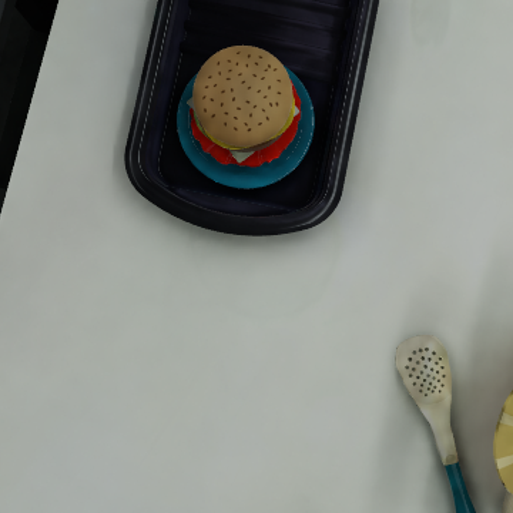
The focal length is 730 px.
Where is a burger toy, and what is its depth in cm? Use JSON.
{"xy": [248, 96], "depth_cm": 47.0}
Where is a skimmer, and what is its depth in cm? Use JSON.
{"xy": [435, 405], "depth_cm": 52.2}
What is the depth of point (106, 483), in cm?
52.0
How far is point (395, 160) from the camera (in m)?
0.544
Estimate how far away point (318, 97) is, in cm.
54.3
